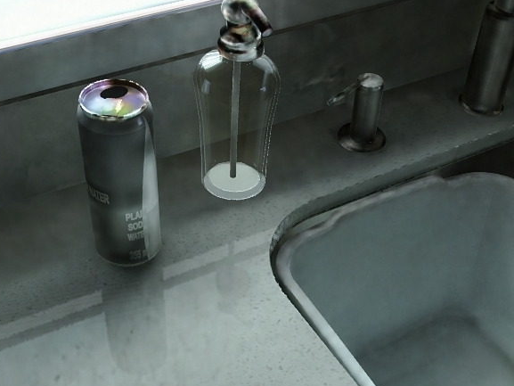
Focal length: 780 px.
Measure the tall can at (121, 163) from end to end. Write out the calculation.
Real span ~ 15.9 cm
Edge pixels: (110, 79), (135, 265)
Span in pixels = sqrt((135 - 110)**2 + (265 - 79)**2) = 188 px
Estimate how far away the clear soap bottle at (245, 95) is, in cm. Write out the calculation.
Real span ~ 7.4 cm
Edge pixels: (195, 95), (278, 95)
Span in pixels = 278 - 195 = 83 px
Distance = focal length * real span / span in pixels = 780 * 7.4 / 83 = 69.5 cm
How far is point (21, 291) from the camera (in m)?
0.66
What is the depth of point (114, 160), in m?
0.60
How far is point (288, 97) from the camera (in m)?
0.83
